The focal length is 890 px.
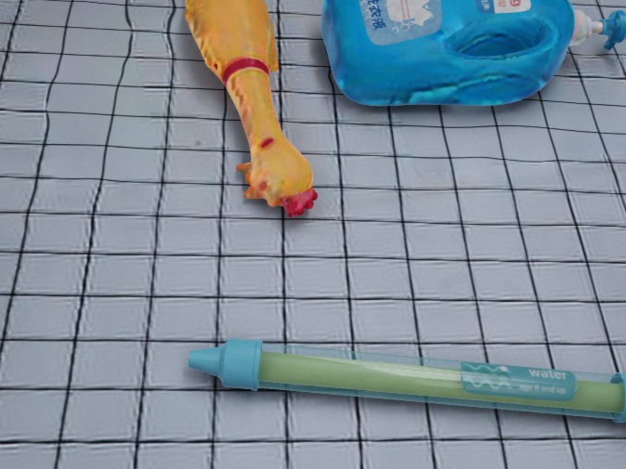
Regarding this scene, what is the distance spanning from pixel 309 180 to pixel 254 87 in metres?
0.103

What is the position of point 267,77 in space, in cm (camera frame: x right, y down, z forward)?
(-3.9, -13.4, 77.0)

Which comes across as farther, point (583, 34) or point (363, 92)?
point (583, 34)

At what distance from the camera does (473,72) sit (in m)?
0.779

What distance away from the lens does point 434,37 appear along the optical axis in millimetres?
774

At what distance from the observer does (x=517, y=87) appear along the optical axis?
80.1 cm

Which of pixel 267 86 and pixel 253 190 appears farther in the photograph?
pixel 267 86

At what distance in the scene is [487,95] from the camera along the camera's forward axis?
0.799 metres

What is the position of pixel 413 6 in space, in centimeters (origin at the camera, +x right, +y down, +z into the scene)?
(9.0, -20.2, 79.9)

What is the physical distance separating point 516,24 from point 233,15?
10.19 inches

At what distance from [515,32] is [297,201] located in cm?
28.6

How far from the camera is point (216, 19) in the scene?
2.564 feet

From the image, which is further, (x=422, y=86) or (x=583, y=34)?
(x=583, y=34)

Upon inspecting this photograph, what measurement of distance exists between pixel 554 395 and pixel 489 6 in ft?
1.259

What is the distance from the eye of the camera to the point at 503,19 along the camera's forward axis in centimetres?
81.7

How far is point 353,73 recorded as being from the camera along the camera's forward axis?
77.7 centimetres

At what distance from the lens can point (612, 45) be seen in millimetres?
876
